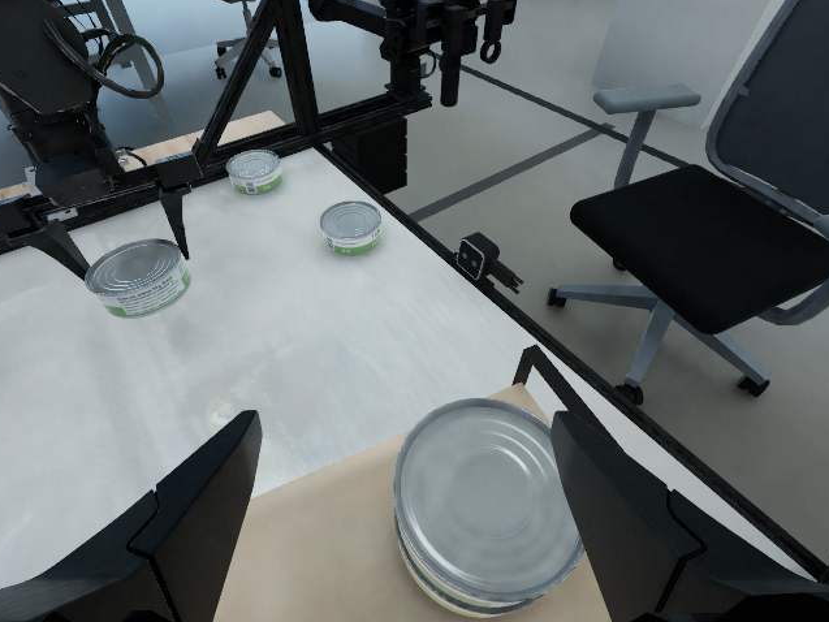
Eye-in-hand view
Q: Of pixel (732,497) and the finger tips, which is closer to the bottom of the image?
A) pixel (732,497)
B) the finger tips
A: A
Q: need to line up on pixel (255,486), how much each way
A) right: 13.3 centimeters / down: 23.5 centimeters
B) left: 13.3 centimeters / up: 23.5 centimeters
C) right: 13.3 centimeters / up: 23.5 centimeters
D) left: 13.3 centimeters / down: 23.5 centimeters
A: D
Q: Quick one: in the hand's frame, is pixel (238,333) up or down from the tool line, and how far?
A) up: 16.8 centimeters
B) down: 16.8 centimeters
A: B
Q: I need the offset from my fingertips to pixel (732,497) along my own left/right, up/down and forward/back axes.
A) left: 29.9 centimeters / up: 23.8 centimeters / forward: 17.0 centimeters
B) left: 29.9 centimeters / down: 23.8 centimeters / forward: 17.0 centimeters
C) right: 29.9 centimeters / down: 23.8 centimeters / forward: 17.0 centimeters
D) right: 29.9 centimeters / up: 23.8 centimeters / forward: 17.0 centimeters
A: C
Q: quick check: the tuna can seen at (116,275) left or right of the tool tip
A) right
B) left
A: B
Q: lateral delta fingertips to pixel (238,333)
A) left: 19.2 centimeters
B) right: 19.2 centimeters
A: A
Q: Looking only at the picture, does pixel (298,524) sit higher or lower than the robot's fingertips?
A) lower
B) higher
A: A
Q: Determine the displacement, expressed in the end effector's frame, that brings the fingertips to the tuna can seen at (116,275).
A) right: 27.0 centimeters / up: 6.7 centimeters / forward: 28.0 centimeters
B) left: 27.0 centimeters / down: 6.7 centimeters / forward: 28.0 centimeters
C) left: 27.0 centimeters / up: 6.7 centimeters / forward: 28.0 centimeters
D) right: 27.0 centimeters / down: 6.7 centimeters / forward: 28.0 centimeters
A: B
